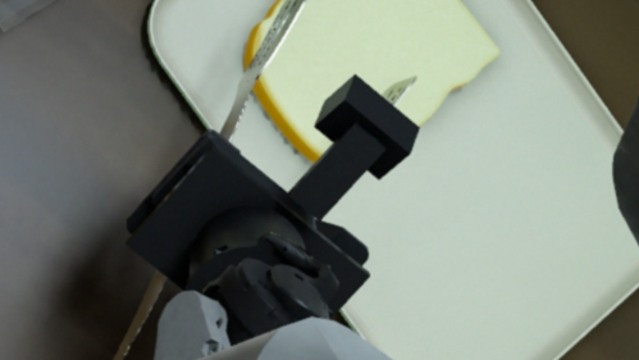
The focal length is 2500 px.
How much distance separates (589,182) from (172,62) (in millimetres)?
272

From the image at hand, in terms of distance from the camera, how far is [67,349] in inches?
52.48

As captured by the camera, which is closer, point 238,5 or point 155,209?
point 155,209

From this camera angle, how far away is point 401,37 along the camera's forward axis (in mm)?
1440

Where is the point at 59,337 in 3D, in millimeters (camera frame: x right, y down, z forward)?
(-139, 84, 1333)

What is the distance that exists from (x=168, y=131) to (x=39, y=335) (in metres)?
0.139

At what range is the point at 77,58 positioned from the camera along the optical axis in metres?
1.370

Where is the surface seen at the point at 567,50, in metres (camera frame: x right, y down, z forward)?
(0.150, -0.078, 1.507)

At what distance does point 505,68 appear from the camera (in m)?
1.482

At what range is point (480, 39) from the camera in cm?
146.2

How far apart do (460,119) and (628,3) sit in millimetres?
148

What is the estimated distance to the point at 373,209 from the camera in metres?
1.425

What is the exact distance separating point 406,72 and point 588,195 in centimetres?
14.1

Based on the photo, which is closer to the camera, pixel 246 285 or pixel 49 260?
pixel 246 285

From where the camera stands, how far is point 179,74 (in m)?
1.391

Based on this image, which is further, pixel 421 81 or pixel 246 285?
pixel 421 81

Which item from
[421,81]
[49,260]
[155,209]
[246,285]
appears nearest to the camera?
[246,285]

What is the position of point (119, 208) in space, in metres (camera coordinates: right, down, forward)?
(-0.109, 0.015, 1.363)

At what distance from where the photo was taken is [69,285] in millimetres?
1341

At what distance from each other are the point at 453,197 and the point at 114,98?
8.36 inches

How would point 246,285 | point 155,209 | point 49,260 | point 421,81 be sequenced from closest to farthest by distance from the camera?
point 246,285 → point 155,209 → point 49,260 → point 421,81

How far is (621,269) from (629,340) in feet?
0.138

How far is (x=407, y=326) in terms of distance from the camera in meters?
1.419
